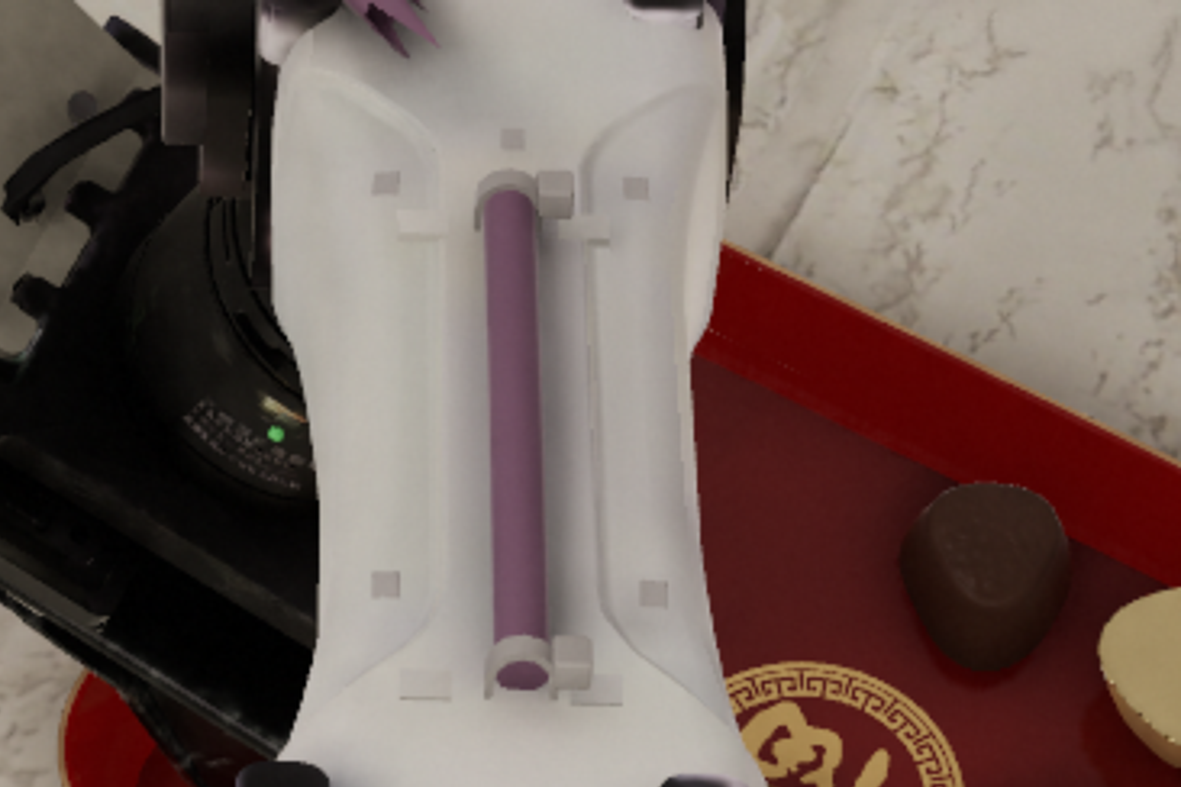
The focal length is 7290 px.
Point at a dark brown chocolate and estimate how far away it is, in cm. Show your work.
Pixel: (979, 566)
Edge pixels: (949, 490), (1030, 651)
Size in the image = √((1030 − 949)² + (651 − 490)²) = 180 px
Real size ≈ 3.2 cm
Depth = focal length × real size / size in the image = 7290 × 3.2 / 180 = 129.6 cm
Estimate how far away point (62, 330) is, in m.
1.19
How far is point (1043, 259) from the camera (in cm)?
136.2
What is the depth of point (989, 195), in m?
1.37
